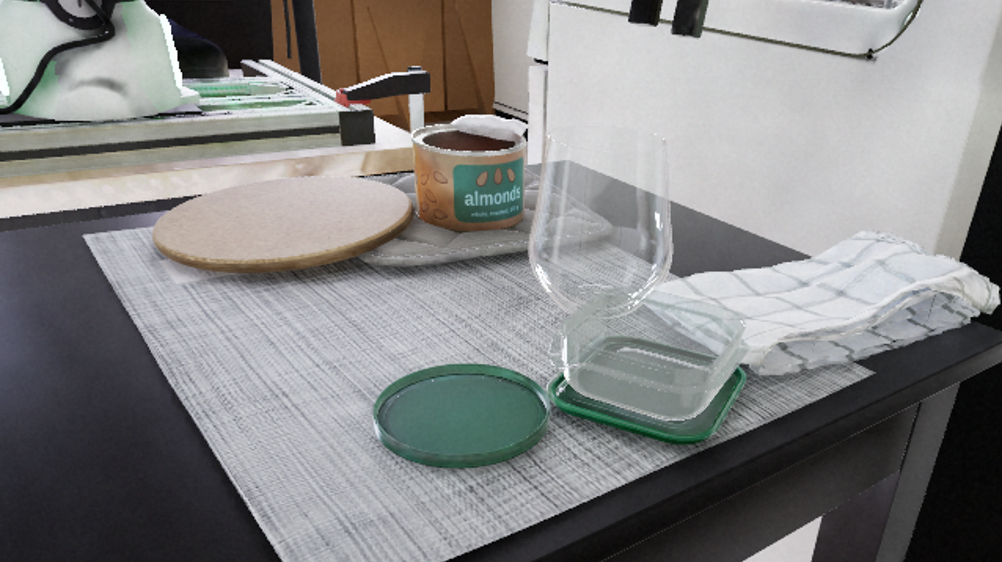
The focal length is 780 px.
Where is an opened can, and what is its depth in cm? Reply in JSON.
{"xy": [473, 181], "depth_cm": 56.6}
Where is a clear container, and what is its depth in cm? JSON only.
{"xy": [671, 357], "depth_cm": 43.8}
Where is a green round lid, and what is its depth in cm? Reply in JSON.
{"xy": [503, 402], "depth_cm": 39.4}
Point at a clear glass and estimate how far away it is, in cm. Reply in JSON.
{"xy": [616, 231], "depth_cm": 44.3}
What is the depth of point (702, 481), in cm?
35.5
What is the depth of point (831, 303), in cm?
50.0
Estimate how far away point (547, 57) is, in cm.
104.7
